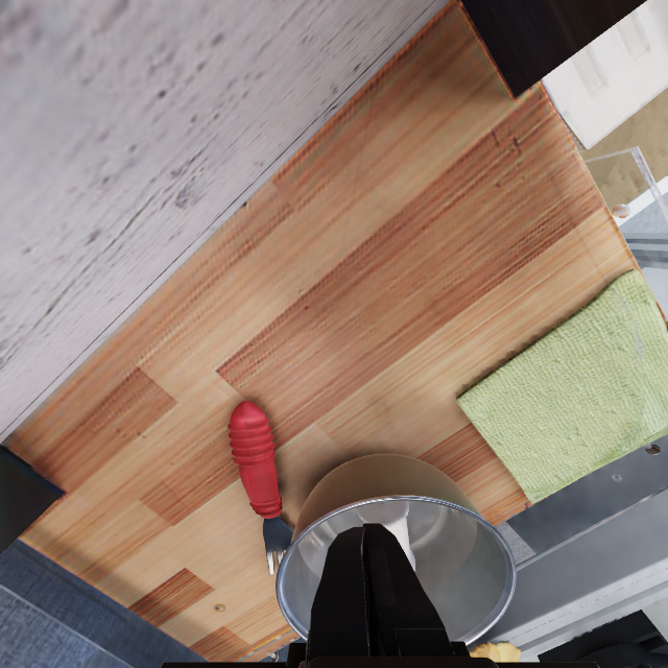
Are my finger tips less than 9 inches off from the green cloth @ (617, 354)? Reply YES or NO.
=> YES
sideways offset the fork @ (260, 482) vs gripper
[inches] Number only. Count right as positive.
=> -2.0
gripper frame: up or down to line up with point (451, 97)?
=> up
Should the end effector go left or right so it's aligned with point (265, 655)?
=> left
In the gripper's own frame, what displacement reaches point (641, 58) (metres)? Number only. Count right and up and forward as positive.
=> 0.117, 0.193, 0.026
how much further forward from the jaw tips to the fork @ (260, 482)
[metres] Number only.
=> 0.068
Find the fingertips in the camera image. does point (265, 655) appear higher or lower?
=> lower
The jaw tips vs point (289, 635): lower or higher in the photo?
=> higher
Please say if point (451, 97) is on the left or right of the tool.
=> right
